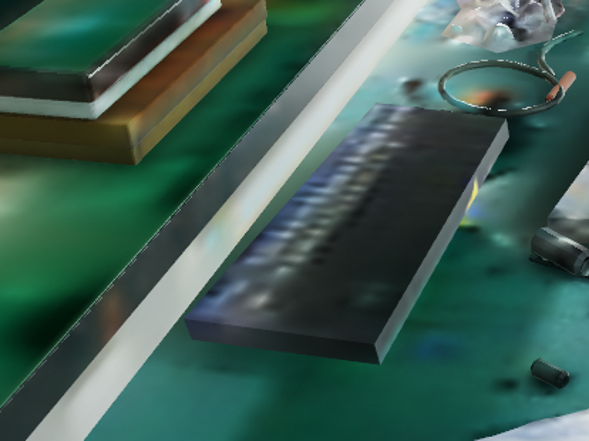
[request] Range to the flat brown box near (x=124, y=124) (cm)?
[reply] 58.2 cm.
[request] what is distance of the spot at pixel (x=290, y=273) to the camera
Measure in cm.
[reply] 99.4 cm.
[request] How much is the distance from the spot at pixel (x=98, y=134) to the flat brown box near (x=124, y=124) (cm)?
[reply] 1.5 cm.
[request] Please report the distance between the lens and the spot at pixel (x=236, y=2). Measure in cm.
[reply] 69.7 cm.
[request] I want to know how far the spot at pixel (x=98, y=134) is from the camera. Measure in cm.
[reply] 59.0 cm.
